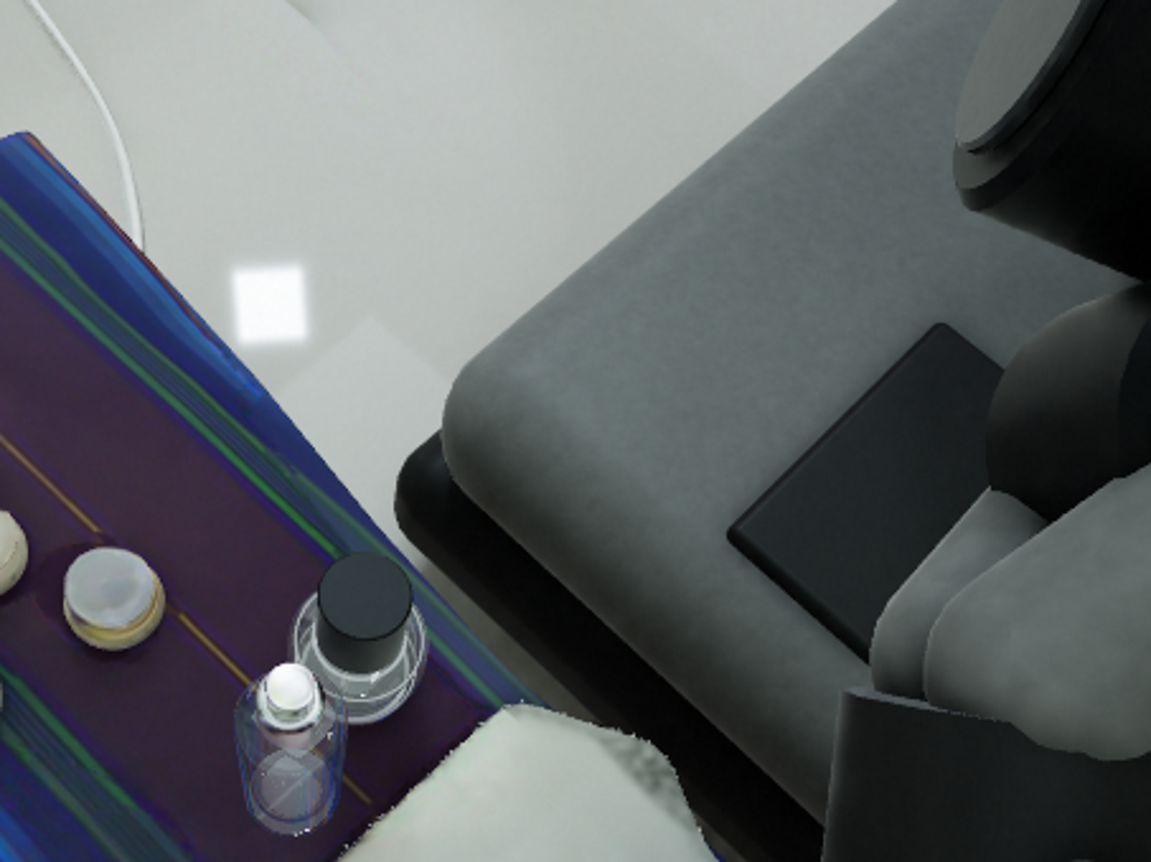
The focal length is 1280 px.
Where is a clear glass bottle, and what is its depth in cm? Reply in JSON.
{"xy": [306, 786], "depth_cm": 35.4}
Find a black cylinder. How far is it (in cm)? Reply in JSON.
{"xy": [367, 583], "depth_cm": 36.9}
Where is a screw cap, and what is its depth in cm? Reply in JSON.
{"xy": [118, 601], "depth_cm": 41.9}
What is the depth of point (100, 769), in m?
0.41
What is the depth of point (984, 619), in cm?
20.5
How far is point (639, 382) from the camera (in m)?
0.54
